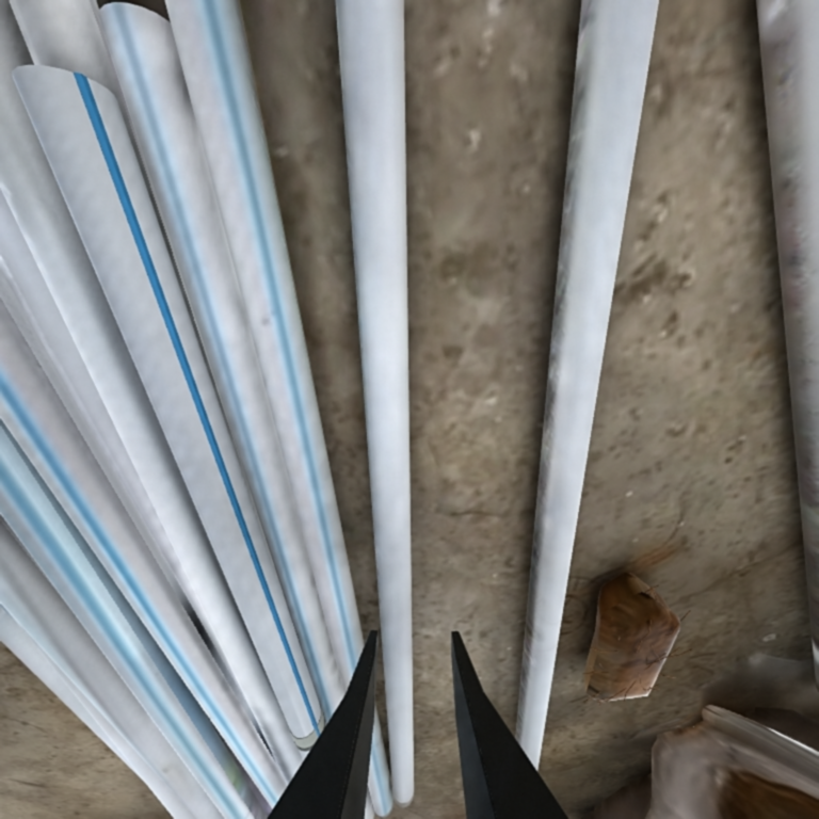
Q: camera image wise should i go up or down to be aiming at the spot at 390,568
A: From the wrist cam's viewpoint, getting the tool on the spot at 390,568 means going up.
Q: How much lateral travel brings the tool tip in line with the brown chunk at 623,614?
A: To line the gripper up with the brown chunk, it needs to move 9.9 cm right.
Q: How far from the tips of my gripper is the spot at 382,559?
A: Measured at the fingertips, my distance to the spot at 382,559 is 4.2 cm.
